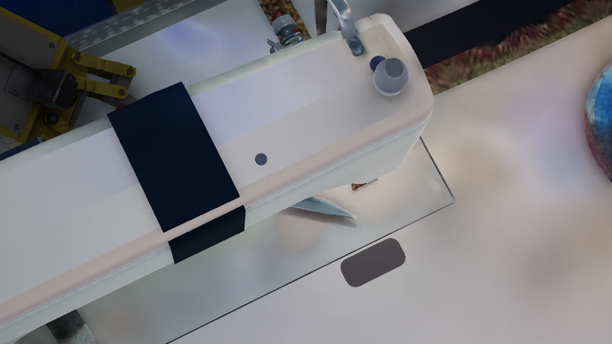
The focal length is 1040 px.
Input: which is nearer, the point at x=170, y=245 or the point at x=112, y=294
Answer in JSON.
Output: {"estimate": "point at x=170, y=245"}
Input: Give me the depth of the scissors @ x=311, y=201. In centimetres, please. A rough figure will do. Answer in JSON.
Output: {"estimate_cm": 89}
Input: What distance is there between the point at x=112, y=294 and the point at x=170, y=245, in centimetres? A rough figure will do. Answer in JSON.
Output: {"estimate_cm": 22}
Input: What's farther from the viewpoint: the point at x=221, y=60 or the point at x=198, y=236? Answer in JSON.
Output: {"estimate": "point at x=221, y=60"}
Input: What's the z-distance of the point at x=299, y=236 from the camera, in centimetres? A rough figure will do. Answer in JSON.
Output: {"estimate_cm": 89}
